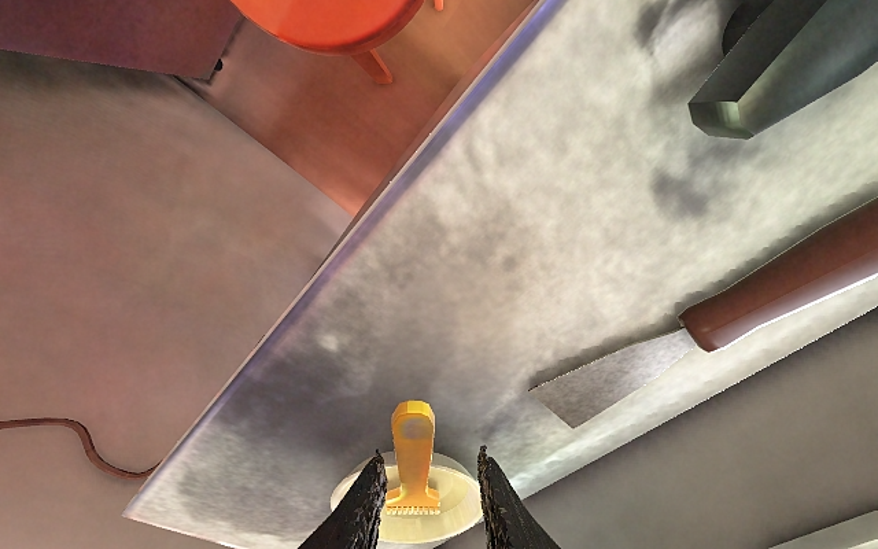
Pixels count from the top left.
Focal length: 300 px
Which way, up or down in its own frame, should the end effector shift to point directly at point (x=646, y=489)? down
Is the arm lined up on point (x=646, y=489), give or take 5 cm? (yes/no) No
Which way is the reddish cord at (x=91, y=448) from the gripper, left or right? left
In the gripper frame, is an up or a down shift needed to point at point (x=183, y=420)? down
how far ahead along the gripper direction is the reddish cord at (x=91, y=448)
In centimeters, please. 7.5
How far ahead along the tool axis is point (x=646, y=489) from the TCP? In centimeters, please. 2.0
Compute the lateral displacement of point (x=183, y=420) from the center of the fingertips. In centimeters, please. left: 24.0
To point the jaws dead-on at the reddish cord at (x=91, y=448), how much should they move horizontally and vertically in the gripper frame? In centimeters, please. left: 24.5; down: 7.3
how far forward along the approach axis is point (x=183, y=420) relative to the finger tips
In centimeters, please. 13.8
